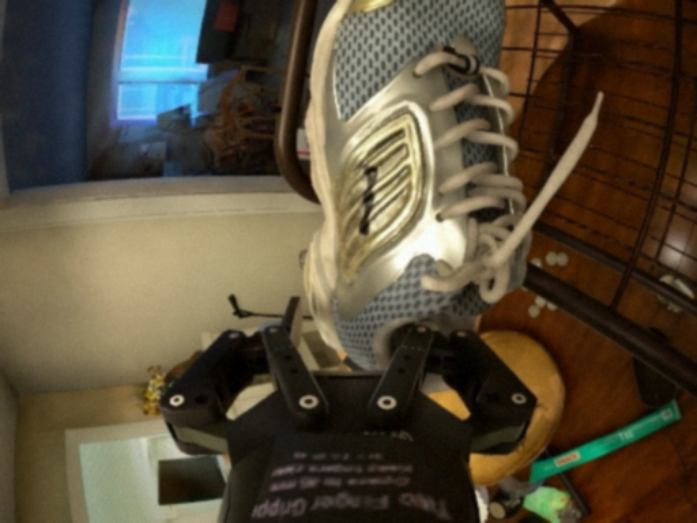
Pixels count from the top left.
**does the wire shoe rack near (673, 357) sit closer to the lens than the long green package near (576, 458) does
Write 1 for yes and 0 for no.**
1

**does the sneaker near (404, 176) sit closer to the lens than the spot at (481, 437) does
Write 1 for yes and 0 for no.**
0

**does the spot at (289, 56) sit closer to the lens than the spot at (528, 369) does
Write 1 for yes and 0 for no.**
1

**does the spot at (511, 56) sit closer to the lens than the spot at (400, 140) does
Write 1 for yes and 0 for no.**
0

